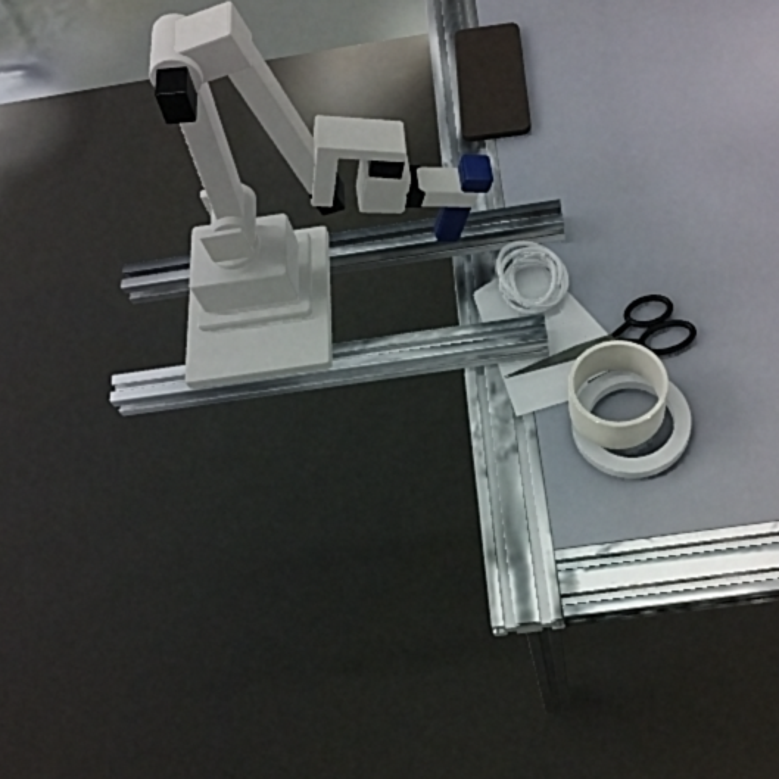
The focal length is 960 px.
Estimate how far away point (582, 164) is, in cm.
100.4
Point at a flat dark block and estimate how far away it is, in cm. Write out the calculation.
Position in the image: (491, 89)
Edge pixels: (458, 86), (525, 77)
Apparent size = sqrt((525 - 458)**2 + (86 - 77)**2) = 68 px
Physical size ~ 7.5 cm
Depth = focal length * physical size / apparent size = 960 * 7.5 / 68 = 105.9 cm
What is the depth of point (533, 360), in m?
0.899
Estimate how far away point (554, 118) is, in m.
1.038
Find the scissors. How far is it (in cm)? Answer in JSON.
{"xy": [564, 357], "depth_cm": 89.2}
